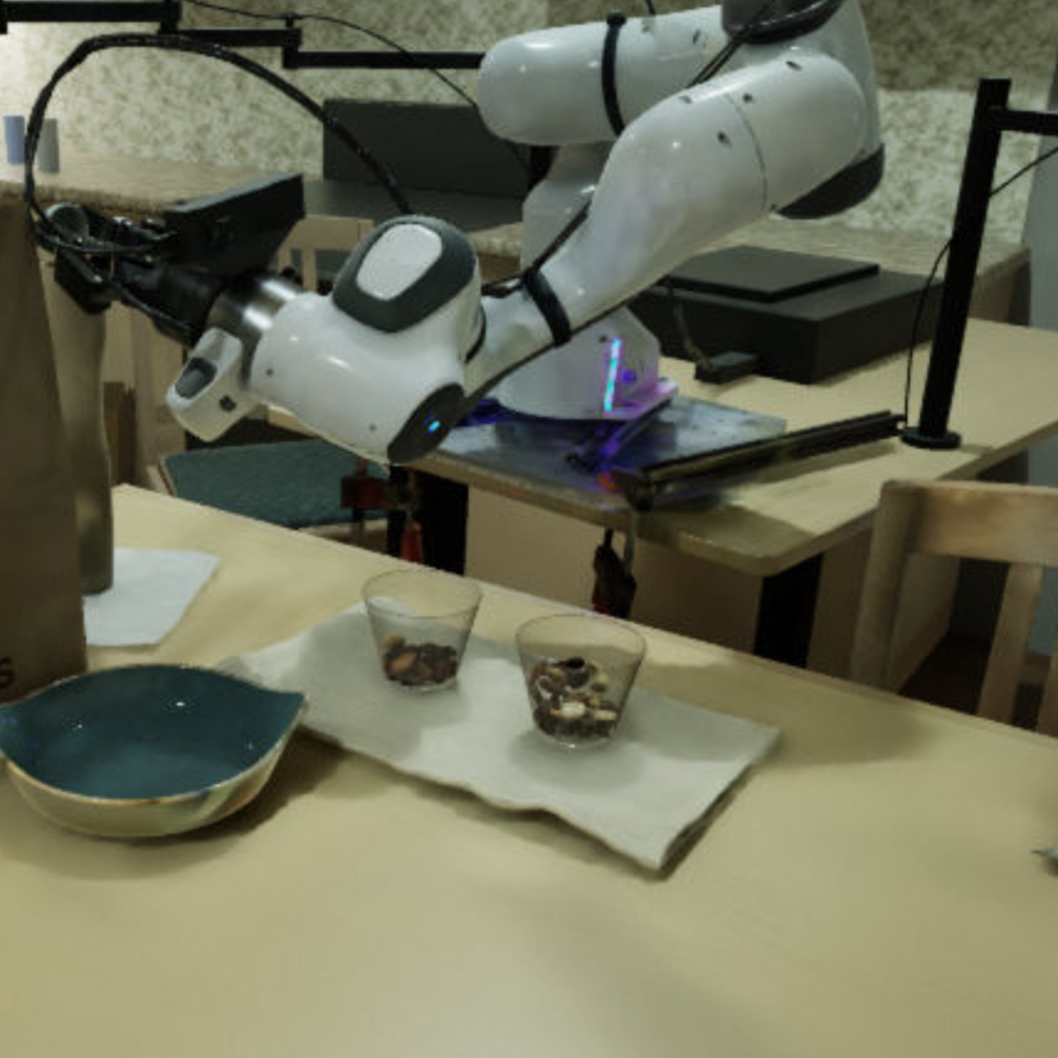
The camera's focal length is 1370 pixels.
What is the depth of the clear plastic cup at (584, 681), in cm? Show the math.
Physical span ~ 7.1 cm
Edges: (525, 681), (633, 681)
Span in pixels = 633 - 525 = 108 px
Depth = focal length * physical span / span in pixels = 1370 * 7.1 / 108 = 90.1 cm
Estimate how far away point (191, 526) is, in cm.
133.5
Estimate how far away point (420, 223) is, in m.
0.971
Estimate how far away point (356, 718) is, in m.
0.961
